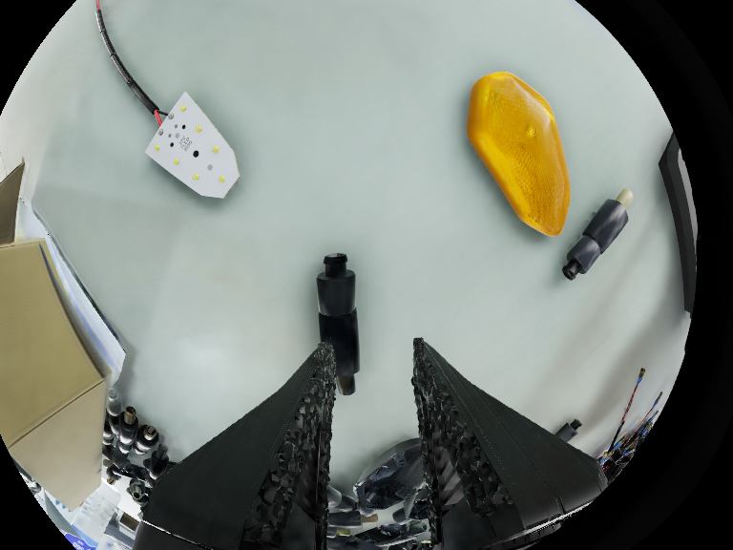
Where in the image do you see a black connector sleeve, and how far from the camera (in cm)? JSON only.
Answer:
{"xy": [600, 226], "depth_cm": 10.4}

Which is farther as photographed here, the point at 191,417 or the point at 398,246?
the point at 191,417

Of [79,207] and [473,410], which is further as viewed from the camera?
[79,207]

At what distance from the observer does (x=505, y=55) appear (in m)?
0.089

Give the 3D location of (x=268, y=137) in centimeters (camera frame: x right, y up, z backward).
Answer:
(-4.1, 5.7, -10.0)

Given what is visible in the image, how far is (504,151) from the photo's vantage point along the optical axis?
0.094 metres

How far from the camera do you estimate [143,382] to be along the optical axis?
13.8cm

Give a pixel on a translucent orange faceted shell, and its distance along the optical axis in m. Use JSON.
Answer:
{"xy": [520, 141], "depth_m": 0.091}

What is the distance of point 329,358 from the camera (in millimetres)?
90

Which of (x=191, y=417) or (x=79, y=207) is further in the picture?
(x=191, y=417)

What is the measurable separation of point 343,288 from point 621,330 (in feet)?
0.690

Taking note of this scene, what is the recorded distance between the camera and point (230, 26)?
79mm

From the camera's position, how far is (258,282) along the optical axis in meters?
0.119

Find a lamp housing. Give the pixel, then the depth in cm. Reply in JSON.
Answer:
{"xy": [394, 465], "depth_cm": 16.3}

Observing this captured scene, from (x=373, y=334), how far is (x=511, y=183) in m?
0.093

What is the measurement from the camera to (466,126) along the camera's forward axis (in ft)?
0.332

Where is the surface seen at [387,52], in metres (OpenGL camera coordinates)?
(0.009, 0.094, -0.090)

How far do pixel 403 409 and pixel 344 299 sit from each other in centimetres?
8.5

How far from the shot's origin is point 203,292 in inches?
4.70

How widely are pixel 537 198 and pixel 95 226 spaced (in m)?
0.233
